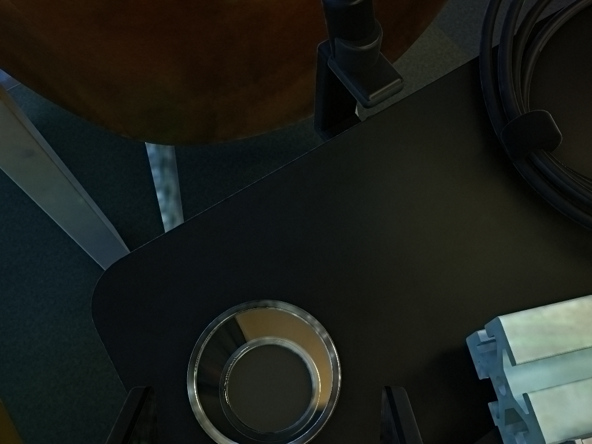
how far between the small glass located at <250, 360> and point <446, 43>
In inches, please.
46.6 inches

Is the small glass located at <250, 360> less than 10 inches from the camera? Yes or no?
Yes

How far back is point <446, 43> relative to point <30, 263>, as seen by the camera? In inches, please.
7.8 inches

If I'm looking through this camera, how far away is point <269, 192>? In inches, please.
9.9 inches

depth of point <314, 214>
In inches, please.
9.7 inches

Please report the distance between the lens and point <279, 170>. In inches, please.
10.0 inches

